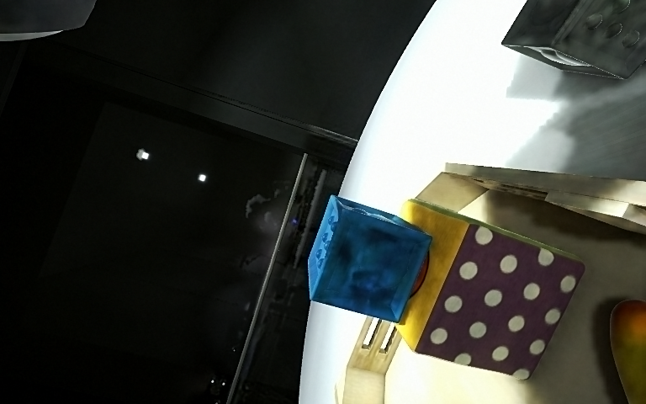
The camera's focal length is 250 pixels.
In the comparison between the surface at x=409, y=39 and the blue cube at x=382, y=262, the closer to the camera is the blue cube at x=382, y=262.
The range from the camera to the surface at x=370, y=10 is 45 inches.
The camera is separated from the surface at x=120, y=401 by 47 inches.
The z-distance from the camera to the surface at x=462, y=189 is 9 inches.
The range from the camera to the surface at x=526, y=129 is 8 inches.
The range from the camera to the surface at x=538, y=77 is 8 inches.
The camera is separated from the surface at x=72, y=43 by 39 inches.
